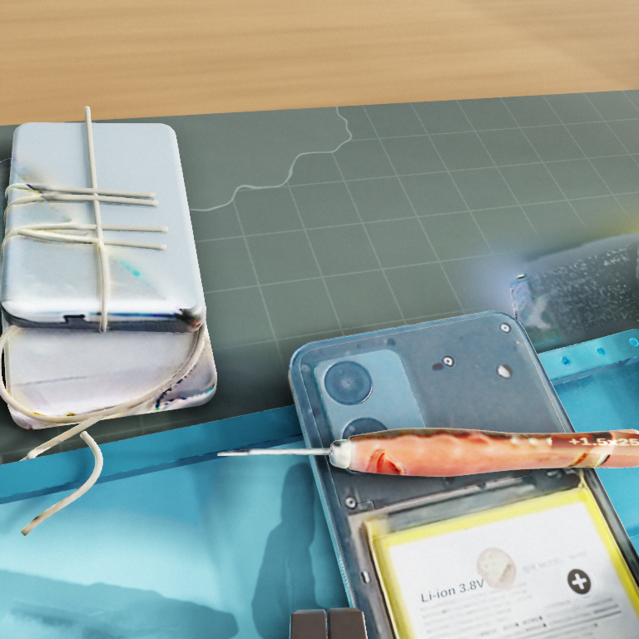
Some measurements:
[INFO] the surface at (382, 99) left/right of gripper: right
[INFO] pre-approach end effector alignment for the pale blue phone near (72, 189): 3.2 inches left, then 3.4 inches up
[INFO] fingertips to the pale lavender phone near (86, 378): 3.8 inches
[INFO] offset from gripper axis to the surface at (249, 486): 0.8 inches left, then 0.4 inches up
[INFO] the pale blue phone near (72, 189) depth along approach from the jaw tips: 4.1 inches
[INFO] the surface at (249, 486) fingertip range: 1.9 inches
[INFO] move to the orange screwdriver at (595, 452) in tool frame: 2.9 inches right, then 1.2 inches up, then 1.0 inches forward
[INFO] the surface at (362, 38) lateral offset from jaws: 1.1 inches right
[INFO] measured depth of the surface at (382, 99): 13.1 inches
